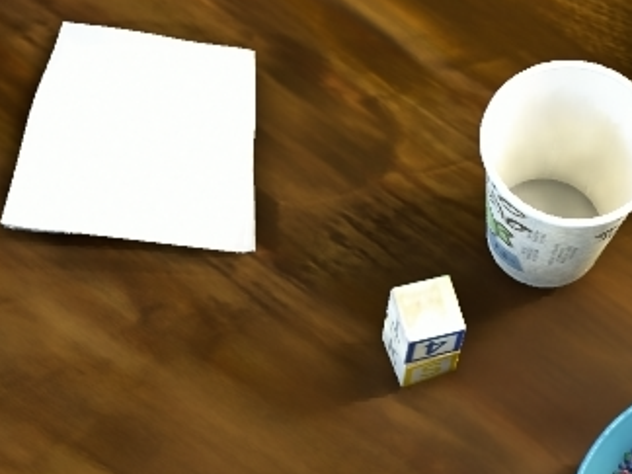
Query: camera to the white paper towel at (x=170, y=180) distance pls
Measure in feet.
Result: The depth is 4.7 feet.
Query: How far into the scene is the spot at pixel (x=172, y=303), counting from the camera, in feet?
Result: That's 4.6 feet.
Query: Please report the distance between the lens and the spot at pixel (x=196, y=395). Measure in feet.
Result: 4.6 feet, roughly.
